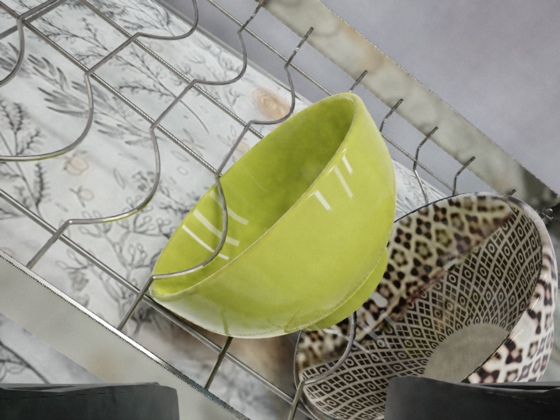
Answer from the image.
Seen from the camera, point (x=428, y=318) lies at a depth of 285 mm.
Seen from the camera, the lime green bowl at (x=322, y=254) lies at a depth of 181 mm.
Seen from the camera, the silver metal dish rack at (x=353, y=51) lies at a depth of 387 mm.
Seen from the camera, point (x=279, y=372) lies at a depth of 282 mm.
Seen from the camera, point (x=492, y=319) lies at a depth of 261 mm.
Seen from the camera, point (x=182, y=76) lies at a depth of 304 mm.
